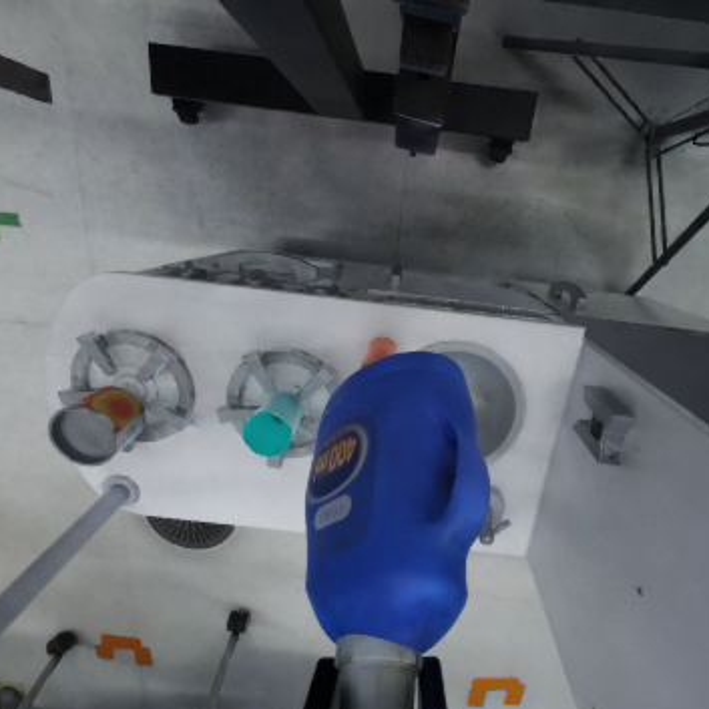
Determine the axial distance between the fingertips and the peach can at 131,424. 33.3cm.
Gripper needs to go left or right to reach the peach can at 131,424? Left.
